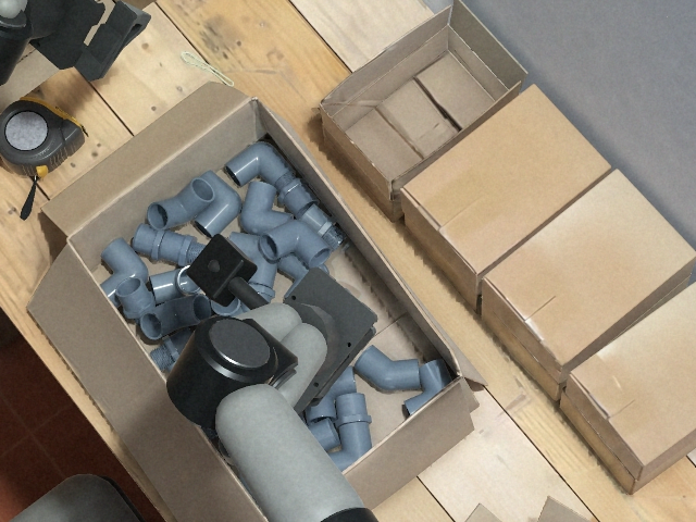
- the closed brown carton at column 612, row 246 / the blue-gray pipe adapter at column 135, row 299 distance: 0.4 meters
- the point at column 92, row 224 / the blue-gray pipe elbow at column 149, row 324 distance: 0.1 meters
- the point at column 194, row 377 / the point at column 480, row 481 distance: 0.4 meters
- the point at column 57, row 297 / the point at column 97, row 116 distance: 0.2 meters
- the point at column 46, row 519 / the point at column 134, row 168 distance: 0.5 meters
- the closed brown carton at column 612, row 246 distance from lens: 1.8 meters
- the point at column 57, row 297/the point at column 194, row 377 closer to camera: The point at column 194, row 377
